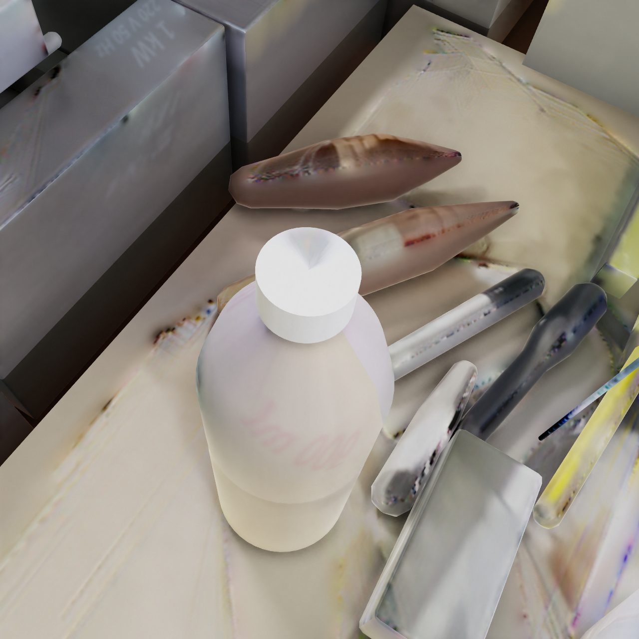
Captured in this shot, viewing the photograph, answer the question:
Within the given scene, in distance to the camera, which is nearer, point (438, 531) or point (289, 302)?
point (289, 302)

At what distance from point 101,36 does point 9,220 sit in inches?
5.90

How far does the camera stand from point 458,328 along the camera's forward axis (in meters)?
0.427

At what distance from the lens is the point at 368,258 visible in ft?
1.396

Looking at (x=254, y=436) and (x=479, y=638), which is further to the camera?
(x=479, y=638)

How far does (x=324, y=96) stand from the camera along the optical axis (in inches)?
24.36

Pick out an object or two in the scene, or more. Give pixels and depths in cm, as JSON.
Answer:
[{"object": "dark grey utensil", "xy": [544, 353], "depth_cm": 42.1}, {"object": "light grey tapered rod", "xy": [442, 423], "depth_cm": 39.2}, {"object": "yellow utensil", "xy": [565, 478], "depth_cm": 36.7}, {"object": "grey box", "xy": [468, 515], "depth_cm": 32.8}, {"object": "brown tapered utensil", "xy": [411, 250], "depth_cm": 43.3}]

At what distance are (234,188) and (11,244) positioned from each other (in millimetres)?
159

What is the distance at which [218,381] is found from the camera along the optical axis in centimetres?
21.6

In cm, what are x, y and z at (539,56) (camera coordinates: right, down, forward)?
(19.6, -23.4, 58.1)

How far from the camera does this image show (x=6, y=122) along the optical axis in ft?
1.225

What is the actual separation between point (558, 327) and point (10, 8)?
373mm

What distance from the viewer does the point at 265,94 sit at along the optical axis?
505 mm

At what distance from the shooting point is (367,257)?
1.396ft

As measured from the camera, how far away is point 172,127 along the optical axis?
43.5 centimetres

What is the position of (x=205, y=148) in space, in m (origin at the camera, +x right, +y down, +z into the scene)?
(-0.085, -0.129, 0.490)

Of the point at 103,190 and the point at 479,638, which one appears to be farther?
the point at 103,190

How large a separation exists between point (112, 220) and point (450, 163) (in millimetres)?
244
